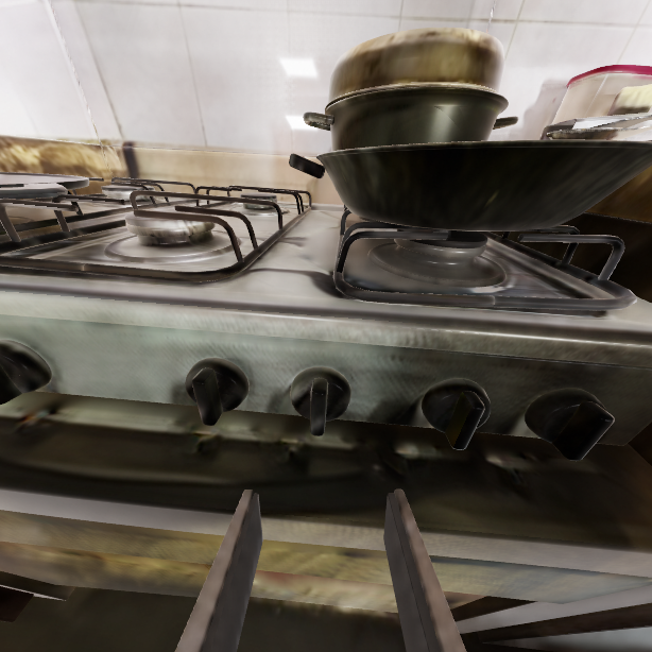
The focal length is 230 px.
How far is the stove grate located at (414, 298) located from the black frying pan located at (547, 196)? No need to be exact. ~8 cm
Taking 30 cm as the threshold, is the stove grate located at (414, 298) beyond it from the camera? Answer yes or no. No
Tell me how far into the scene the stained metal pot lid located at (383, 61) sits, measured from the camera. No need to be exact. ~25 cm
